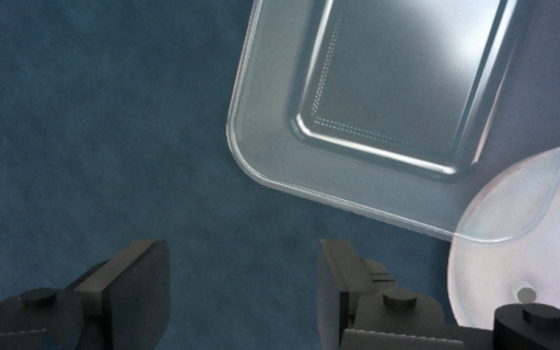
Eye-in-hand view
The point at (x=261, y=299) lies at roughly 9 inches from the camera.
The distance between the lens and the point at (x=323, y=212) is 8 inches.
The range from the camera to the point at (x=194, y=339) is 9 inches.
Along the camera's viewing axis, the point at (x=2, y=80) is 9 inches out.
